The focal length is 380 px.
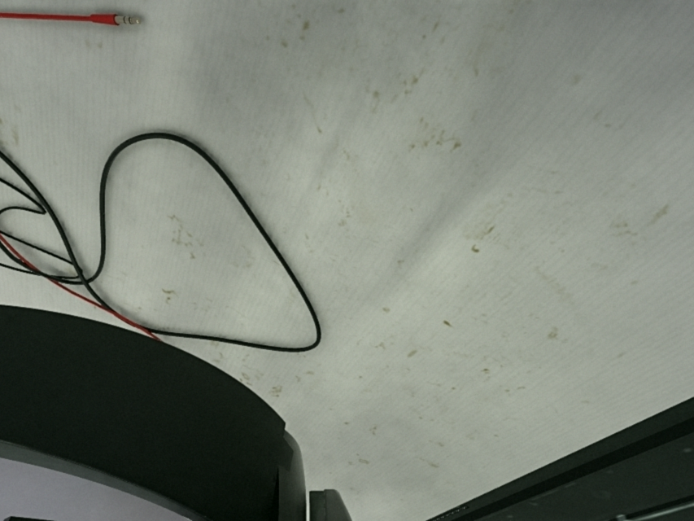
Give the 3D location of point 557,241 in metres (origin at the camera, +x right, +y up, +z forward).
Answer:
(0.117, 0.011, 0.216)

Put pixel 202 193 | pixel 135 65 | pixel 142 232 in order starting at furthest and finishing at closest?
pixel 142 232 > pixel 202 193 > pixel 135 65

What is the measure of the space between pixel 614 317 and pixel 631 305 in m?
0.01

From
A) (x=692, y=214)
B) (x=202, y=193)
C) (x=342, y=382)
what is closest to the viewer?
(x=692, y=214)

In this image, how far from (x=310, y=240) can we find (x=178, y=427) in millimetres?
195

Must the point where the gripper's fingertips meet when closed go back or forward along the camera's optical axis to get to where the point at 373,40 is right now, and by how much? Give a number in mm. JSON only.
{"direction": "forward", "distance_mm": 70}

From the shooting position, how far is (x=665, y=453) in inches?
11.41

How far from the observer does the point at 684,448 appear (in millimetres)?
282

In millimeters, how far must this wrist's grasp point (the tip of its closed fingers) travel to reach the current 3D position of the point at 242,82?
194

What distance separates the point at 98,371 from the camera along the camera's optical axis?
6.2 centimetres

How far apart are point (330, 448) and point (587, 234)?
0.32m

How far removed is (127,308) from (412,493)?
0.35 meters

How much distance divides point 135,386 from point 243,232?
20.8 centimetres

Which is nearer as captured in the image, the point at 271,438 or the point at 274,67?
the point at 271,438

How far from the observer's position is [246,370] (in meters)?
0.36

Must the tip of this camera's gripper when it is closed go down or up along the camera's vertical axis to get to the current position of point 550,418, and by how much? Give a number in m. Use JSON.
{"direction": "down", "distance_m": 0.055}

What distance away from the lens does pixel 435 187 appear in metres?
0.21

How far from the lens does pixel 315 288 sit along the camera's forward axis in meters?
0.28

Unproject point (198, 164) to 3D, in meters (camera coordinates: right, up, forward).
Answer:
(-0.096, 0.062, 0.242)

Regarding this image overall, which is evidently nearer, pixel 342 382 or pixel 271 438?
pixel 271 438

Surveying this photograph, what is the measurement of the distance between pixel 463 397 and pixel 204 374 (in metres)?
0.28

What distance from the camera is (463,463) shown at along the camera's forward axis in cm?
35.5

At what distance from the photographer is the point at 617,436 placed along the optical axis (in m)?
0.31

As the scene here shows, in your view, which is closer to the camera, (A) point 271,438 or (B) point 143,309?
(A) point 271,438

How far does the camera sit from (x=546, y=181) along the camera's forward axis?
199 millimetres

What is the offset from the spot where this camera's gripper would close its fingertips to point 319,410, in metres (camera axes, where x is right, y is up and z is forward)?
(-0.012, -0.079, 0.252)

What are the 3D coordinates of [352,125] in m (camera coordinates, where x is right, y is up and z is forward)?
(0.003, 0.073, 0.206)
